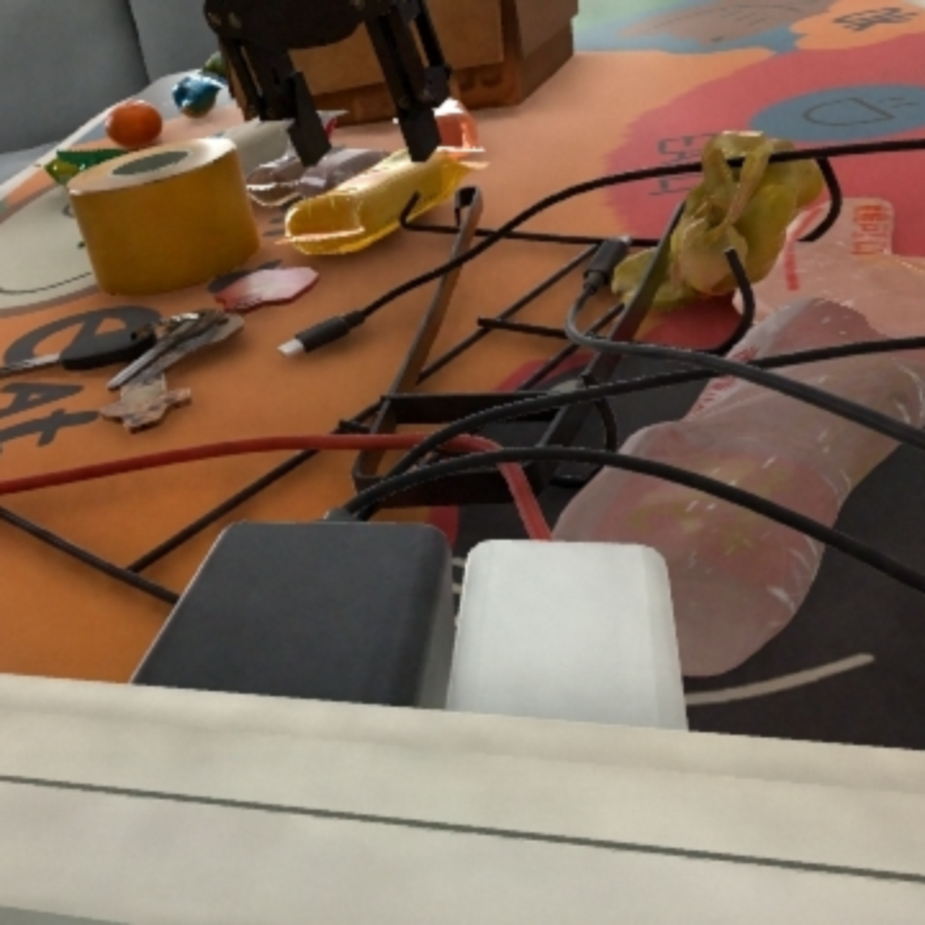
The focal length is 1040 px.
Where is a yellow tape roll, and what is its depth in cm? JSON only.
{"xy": [176, 191], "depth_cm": 42.6}
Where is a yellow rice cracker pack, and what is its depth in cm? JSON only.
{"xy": [348, 224], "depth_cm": 41.9}
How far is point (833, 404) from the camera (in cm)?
16.1
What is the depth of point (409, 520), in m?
0.25
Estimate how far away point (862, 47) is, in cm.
57.0
